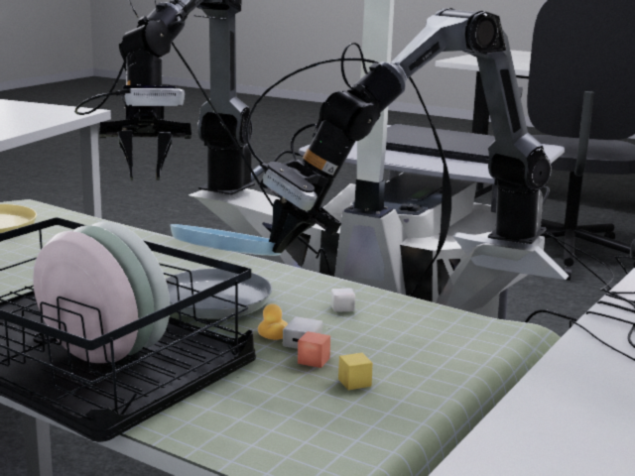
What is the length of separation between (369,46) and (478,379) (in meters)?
0.74

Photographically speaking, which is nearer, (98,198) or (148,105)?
(148,105)

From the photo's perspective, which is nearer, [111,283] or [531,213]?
[111,283]

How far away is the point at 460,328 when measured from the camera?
1422 mm

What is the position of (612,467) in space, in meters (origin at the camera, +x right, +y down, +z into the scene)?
(0.306, 0.238, 0.971)

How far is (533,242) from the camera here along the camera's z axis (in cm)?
161.6

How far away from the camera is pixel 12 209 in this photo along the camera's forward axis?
1.92 metres

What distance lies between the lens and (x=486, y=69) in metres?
1.52

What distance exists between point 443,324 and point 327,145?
0.33 m

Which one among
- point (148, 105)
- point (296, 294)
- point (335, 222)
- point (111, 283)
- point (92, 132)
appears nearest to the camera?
point (111, 283)

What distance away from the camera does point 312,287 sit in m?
1.57

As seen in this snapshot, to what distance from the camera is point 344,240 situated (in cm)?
185.7

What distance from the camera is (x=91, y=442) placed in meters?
2.45

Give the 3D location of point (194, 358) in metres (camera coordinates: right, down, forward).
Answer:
(-0.166, 0.163, 1.266)

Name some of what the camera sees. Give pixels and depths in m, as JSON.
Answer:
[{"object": "blue plate", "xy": [224, 241], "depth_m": 1.368}, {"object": "small white cube", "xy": [338, 296], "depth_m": 1.460}, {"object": "yellow rubber duck", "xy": [274, 317], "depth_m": 1.366}, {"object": "pink plate", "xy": [69, 252], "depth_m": 1.180}, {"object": "black dish rack", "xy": [165, 372], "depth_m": 1.226}, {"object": "yellow cube", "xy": [355, 363], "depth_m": 1.212}]

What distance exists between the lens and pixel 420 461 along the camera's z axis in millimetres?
1085

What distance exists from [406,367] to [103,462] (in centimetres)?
132.0

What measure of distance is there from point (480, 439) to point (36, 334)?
25.92 inches
